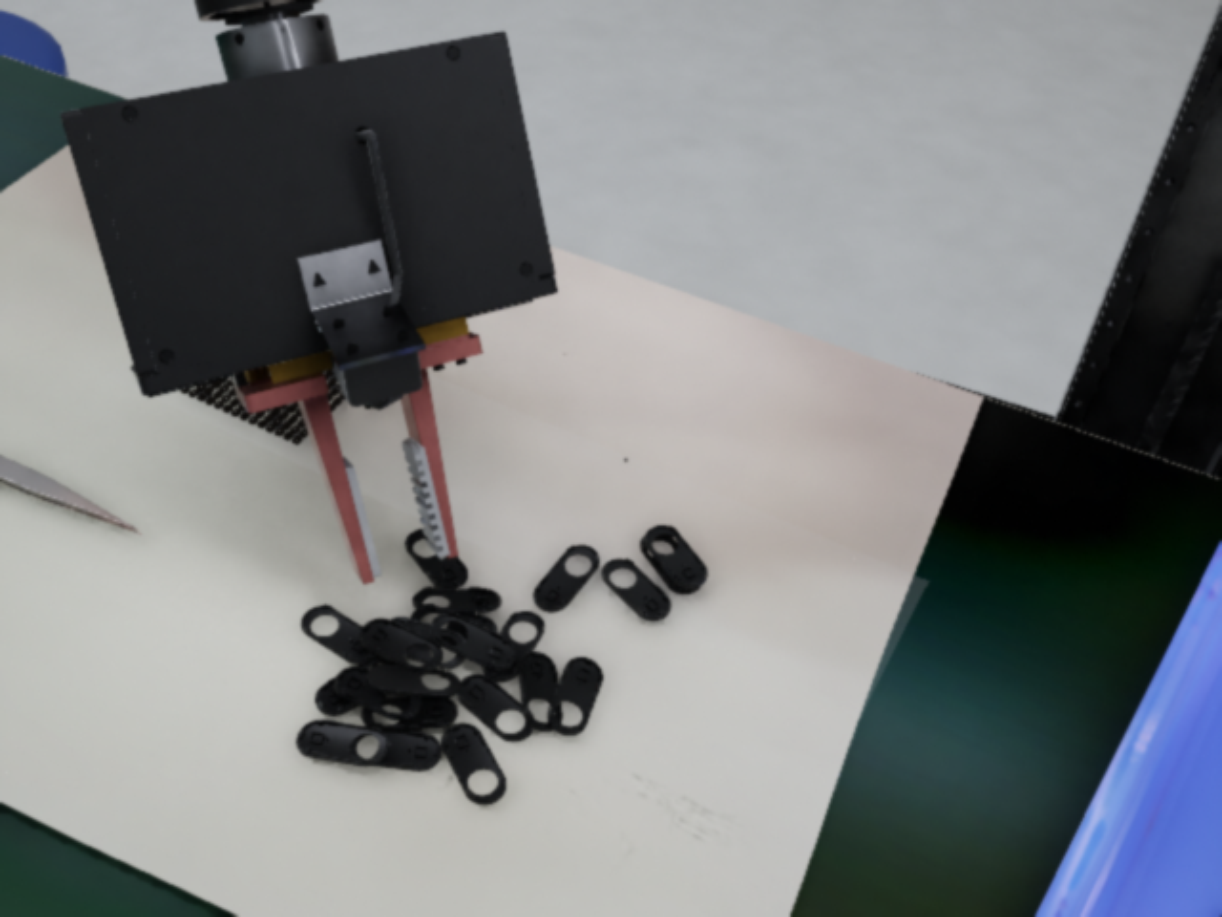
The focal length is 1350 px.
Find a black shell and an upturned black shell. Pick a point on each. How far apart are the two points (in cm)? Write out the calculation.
Black shell: at (455, 572), depth ≈ 50.8 cm
Upturned black shell: at (398, 681), depth ≈ 46.5 cm
Difference in the image plane ≈ 3.7 cm
Depth difference = 50.8 - 46.5 = 4.3 cm
Straight-line distance = sqrt(difference in the image plane^2 + depth difference^2) = sqrt(3.7^2 + 4.3^2) = 5.7 cm
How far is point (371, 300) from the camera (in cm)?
43.4
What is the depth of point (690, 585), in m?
0.502
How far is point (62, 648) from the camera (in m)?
0.477
